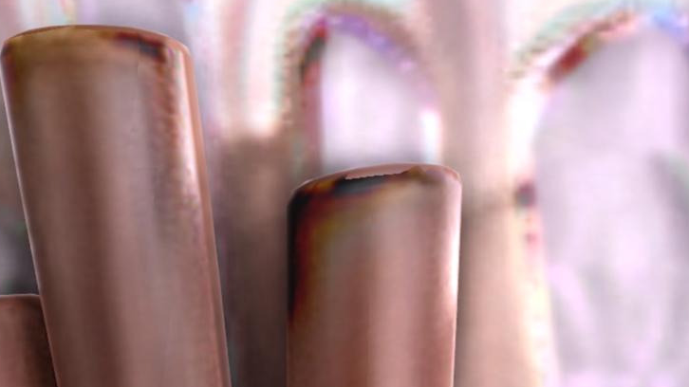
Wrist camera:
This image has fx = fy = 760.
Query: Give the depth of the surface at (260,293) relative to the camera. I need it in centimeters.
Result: Approx. 10.3 cm
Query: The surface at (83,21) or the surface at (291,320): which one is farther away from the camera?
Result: The surface at (83,21)
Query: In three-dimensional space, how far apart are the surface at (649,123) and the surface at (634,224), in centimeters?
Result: Approx. 1.2 cm
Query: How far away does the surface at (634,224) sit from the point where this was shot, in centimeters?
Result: Approx. 9.2 cm
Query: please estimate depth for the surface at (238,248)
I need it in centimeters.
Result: Approx. 10.4 cm
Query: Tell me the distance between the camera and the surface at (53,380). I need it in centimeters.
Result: Approx. 10.6 cm
